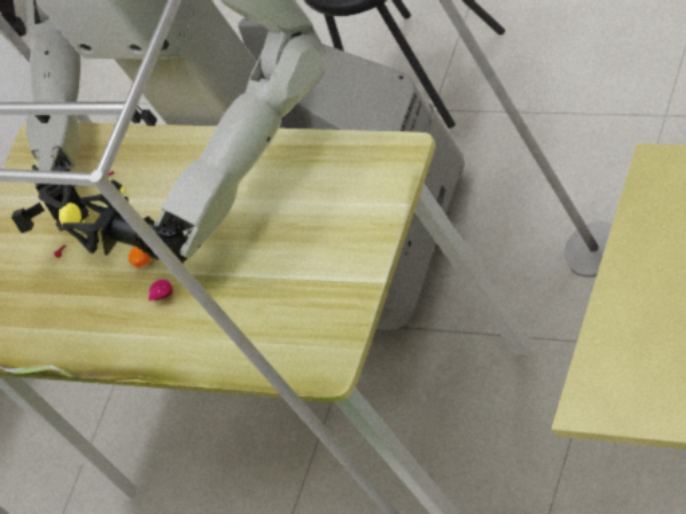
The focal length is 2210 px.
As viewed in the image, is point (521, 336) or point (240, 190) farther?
point (521, 336)

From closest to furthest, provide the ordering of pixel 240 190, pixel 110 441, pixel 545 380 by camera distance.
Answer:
pixel 240 190, pixel 545 380, pixel 110 441

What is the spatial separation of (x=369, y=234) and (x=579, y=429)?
2.139 feet

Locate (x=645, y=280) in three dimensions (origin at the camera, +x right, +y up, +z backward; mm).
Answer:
(535, -41, -3907)

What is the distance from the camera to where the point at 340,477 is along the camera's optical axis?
4.871 metres

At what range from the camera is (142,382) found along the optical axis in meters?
4.261

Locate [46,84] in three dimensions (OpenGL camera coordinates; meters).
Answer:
(-0.610, 0.354, -4.542)

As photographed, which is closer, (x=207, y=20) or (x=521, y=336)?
(x=207, y=20)

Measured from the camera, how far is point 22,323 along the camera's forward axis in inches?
176.28

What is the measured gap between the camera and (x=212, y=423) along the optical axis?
16.737 feet

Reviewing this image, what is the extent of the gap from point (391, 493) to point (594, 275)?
65.7cm

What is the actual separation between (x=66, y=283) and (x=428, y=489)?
844mm

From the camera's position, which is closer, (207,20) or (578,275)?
(207,20)

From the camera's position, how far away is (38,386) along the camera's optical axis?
17.675 feet

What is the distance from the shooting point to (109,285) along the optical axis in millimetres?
4434

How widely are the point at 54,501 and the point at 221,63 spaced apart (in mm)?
1249

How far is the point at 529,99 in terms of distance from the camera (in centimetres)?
523.3

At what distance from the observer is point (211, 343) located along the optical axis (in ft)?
13.918

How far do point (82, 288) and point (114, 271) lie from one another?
0.076 meters

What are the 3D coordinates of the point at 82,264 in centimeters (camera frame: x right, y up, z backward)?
(-53.1, -1.5, -449.7)

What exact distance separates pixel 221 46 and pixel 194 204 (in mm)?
455

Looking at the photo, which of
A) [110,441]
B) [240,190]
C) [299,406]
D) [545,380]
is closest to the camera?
[299,406]

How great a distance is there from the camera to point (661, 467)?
179.24 inches
